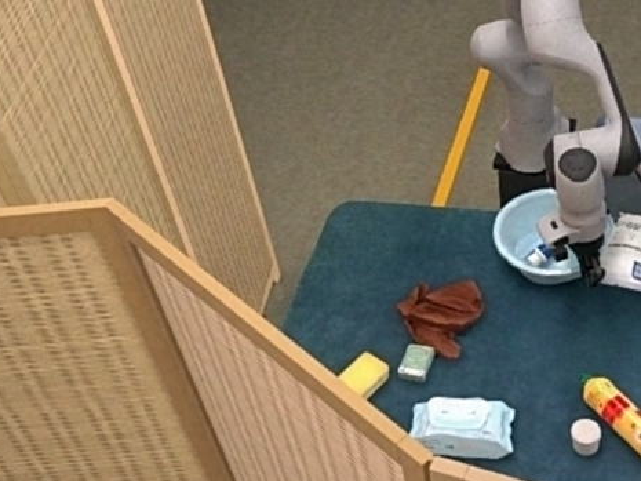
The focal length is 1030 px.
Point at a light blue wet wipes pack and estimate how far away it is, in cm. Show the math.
Location: (458, 430)
Edge pixels: (412, 424), (511, 429)
Span in the image = √((511 − 412)² + (429 − 424)²) = 99 px
Real span ≈ 18.9 cm
Depth = focal length × real span ÷ span in the image = 1030 × 18.9 ÷ 99 = 196.6 cm
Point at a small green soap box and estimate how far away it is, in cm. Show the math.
Location: (423, 357)
Edge pixels: (409, 380), (423, 346)
Span in the image = √((423 − 409)² + (380 − 346)²) = 37 px
Real span ≈ 7.9 cm
Depth = focal length × real span ÷ span in the image = 1030 × 7.9 ÷ 37 = 219.9 cm
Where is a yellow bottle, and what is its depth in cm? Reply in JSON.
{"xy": [629, 422], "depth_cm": 189.5}
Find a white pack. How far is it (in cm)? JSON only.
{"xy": [640, 236], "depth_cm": 211.1}
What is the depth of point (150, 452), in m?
1.536
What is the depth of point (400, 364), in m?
2.126
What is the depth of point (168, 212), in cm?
252.6
